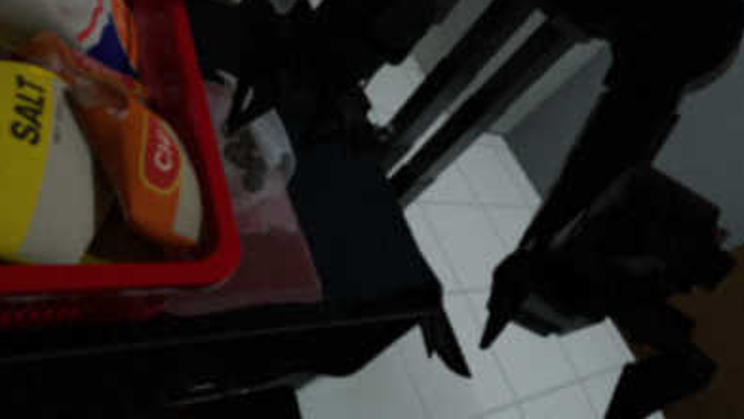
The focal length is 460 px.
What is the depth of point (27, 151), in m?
0.28
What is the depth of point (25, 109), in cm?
29.1
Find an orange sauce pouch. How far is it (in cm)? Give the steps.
Pixel: (162, 197)
Edge pixels: (106, 82), (185, 247)
Span in the image = √((185 - 106)² + (247 - 82)²) = 183 px
Actual span ≈ 12.9 cm
Depth = focal length × actual span / span in the image = 460 × 12.9 / 183 = 32.4 cm
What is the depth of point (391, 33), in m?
0.39
